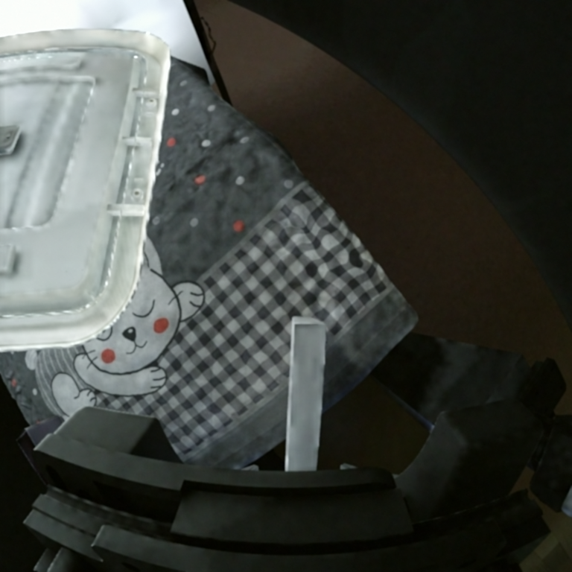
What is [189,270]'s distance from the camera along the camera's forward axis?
0.29 meters

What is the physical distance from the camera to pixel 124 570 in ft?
0.07

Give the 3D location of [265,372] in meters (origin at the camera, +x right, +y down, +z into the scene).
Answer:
(-0.020, 0.084, 0.277)

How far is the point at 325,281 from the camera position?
11.09 inches

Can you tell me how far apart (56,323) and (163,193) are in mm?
204

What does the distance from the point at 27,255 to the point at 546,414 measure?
538 mm

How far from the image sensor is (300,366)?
0.18 metres

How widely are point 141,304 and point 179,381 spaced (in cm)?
8.9

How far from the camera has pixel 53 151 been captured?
137mm

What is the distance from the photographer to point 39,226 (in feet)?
0.40

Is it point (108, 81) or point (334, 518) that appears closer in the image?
point (334, 518)

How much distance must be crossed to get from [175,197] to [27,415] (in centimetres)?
37.1

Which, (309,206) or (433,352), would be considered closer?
(309,206)

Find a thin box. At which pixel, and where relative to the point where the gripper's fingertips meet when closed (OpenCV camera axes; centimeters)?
[300,402], offset (0.2, -2.3, 4.4)

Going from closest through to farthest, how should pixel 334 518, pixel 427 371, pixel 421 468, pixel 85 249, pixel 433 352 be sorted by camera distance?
pixel 334 518 → pixel 421 468 → pixel 85 249 → pixel 427 371 → pixel 433 352

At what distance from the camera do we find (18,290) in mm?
110

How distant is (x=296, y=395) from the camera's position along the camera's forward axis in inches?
7.07

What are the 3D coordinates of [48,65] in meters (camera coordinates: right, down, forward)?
(-0.193, -0.179, 0.136)
